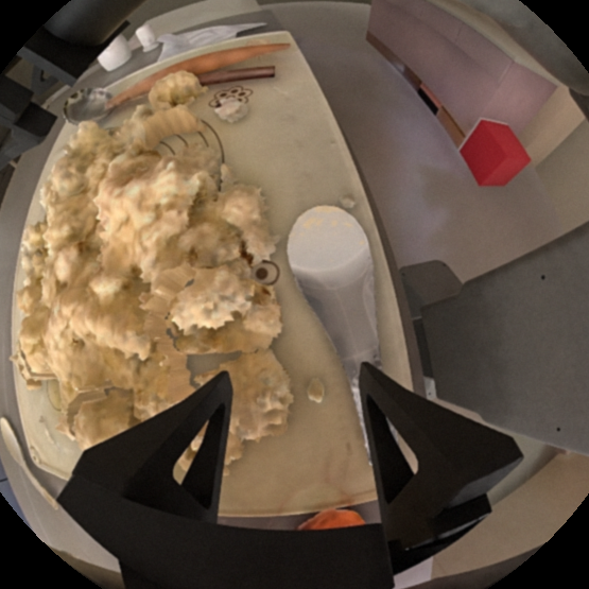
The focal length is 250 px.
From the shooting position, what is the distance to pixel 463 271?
1.152 metres

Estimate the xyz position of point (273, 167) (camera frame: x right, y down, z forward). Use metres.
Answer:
(-0.020, -0.121, 0.216)

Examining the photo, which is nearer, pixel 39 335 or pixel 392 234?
pixel 39 335

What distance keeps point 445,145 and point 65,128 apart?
2010 mm

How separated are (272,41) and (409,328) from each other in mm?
504

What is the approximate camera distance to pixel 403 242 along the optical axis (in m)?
1.192

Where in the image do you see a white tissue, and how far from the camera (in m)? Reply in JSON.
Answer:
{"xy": [195, 36], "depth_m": 0.281}

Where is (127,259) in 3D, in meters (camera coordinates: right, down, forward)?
(-0.133, -0.027, 0.167)

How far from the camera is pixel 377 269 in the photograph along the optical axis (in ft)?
0.636

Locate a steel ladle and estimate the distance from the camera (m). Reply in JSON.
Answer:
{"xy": [94, 104], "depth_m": 0.244}

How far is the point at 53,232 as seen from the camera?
165mm

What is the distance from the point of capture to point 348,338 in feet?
0.581

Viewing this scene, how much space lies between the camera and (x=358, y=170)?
214mm

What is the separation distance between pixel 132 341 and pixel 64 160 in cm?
22.2

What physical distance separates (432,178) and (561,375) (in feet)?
5.045

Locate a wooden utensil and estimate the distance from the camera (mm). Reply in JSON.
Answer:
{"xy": [214, 62], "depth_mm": 238}

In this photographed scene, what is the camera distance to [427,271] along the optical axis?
785mm

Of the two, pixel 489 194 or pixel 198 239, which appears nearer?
pixel 198 239

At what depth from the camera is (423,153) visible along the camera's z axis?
4.285ft
